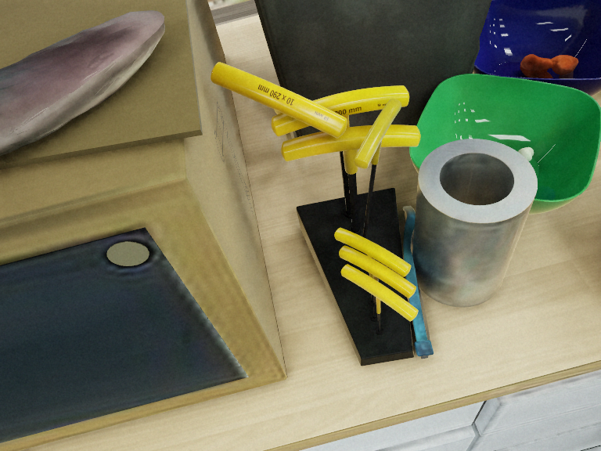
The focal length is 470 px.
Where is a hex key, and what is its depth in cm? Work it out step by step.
Location: (307, 106)
Opposite edges: (212, 70), (345, 129)
Size in pixels = √((345 - 212)² + (129 - 70)²) = 145 px
Physical size ≈ 12.9 cm
Depth = focal length × physical size / size in pixels = 470 × 12.9 / 145 = 41.8 cm
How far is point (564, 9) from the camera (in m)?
0.699
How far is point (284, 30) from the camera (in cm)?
56.0
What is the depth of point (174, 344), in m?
0.380
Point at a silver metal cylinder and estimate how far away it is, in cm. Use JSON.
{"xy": [470, 239], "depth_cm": 41.4}
